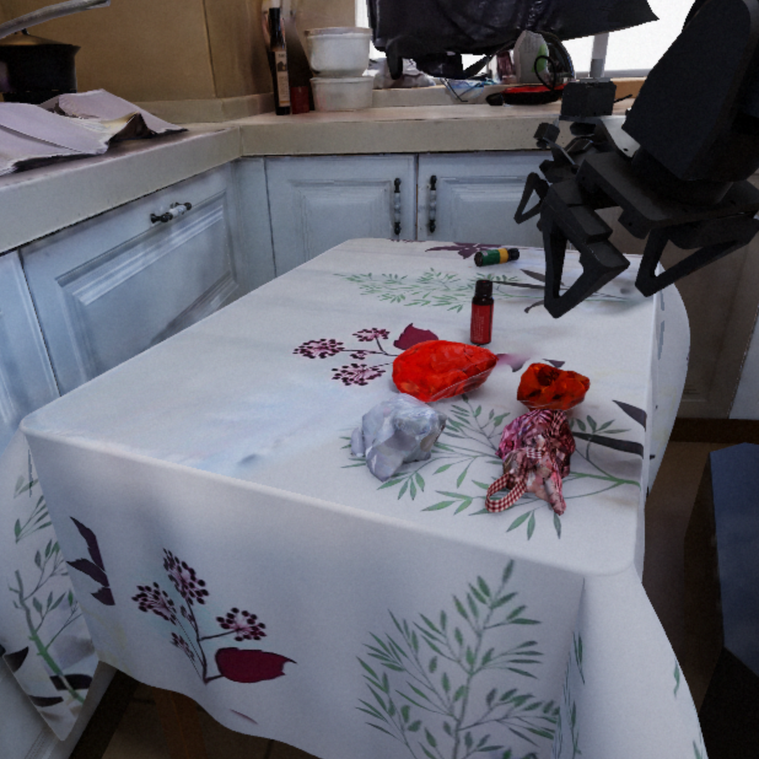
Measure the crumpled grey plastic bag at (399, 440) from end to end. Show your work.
Real size: about 6.4 cm
Endpoints: (362, 420), (431, 457)
Apparent size = sqrt((431 - 362)^2 + (457 - 420)^2) = 78 px
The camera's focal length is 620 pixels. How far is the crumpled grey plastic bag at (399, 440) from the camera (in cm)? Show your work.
Depth = focal length * real size / apparent size = 620 * 6.4 / 78 = 50.9 cm
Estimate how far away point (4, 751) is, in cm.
72.7
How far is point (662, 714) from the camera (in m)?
0.379
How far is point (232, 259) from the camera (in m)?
1.481
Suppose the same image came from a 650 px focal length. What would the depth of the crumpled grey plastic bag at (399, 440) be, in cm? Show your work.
Depth = focal length * real size / apparent size = 650 * 6.4 / 78 = 53.3 cm
